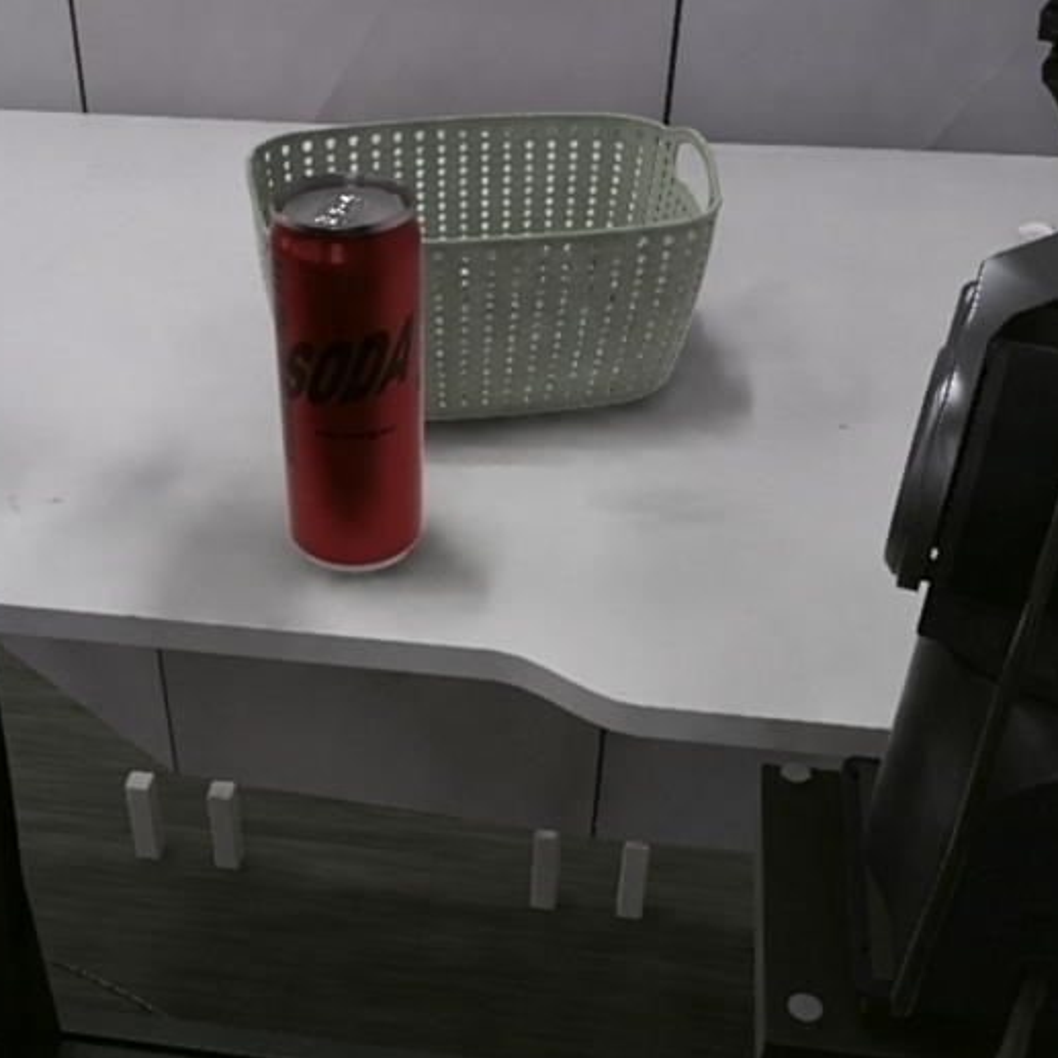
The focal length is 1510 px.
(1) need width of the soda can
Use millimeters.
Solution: 56
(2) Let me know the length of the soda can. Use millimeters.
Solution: 151
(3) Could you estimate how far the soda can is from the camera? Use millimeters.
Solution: 538
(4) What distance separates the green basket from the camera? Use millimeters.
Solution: 688
